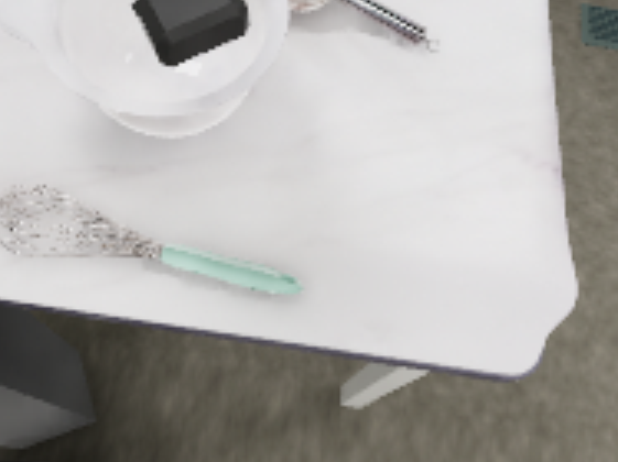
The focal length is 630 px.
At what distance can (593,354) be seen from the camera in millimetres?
1342

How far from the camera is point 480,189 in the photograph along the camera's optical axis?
0.65 metres

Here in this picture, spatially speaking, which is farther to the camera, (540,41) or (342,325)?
(540,41)

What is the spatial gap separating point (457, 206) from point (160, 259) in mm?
298

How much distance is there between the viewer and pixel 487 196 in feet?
2.11

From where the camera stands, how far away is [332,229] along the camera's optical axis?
611mm

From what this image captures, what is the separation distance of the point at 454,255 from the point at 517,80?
226mm

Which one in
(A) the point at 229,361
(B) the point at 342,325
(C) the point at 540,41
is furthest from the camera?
(A) the point at 229,361

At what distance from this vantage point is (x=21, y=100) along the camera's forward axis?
0.62 m

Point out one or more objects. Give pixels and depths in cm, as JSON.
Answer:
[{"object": "whisk", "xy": [206, 265], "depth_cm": 56.0}]

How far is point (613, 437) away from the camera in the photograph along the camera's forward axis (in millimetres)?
1285

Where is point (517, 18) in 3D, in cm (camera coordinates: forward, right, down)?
(73.2, 24.0, -24.8)

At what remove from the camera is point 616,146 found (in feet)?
5.04

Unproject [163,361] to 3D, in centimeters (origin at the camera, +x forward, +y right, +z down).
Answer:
(123.4, -29.0, 25.7)

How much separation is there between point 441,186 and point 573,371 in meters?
0.86

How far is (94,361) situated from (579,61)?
136.8 cm

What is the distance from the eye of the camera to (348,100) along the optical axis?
0.67 metres
